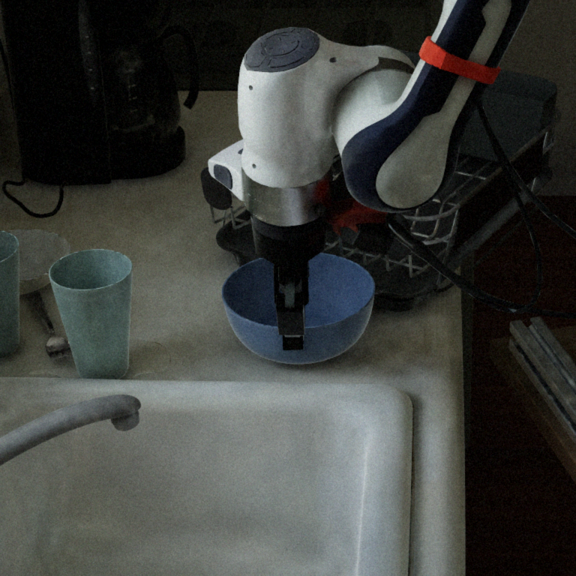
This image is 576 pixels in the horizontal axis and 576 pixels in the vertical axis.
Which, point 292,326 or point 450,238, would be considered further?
point 450,238

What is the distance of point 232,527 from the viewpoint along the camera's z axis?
1.613 m

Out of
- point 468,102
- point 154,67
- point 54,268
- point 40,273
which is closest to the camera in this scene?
point 468,102

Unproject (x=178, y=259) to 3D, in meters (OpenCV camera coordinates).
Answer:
(-0.137, -0.035, 1.849)

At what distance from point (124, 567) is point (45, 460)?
14.7 cm

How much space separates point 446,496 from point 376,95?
0.392m

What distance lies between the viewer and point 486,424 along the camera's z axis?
3.069 meters

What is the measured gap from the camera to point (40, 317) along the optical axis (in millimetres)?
1722

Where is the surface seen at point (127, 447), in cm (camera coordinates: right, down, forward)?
(-17.2, 17.0, 158.5)

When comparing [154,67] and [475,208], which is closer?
[475,208]

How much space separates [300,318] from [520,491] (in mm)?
1510

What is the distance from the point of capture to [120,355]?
5.252ft

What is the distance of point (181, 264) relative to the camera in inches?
72.38

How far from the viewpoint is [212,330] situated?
170.1cm

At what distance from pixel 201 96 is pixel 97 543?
887 millimetres

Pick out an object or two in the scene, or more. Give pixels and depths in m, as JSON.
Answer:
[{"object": "teal cup", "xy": [94, 292], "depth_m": 1.536}, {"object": "fork", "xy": [35, 296], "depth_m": 1.774}, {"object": "faucet spout", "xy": [46, 431], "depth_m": 1.288}]

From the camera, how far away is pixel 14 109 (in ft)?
6.692

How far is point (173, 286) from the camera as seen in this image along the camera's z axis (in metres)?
1.792
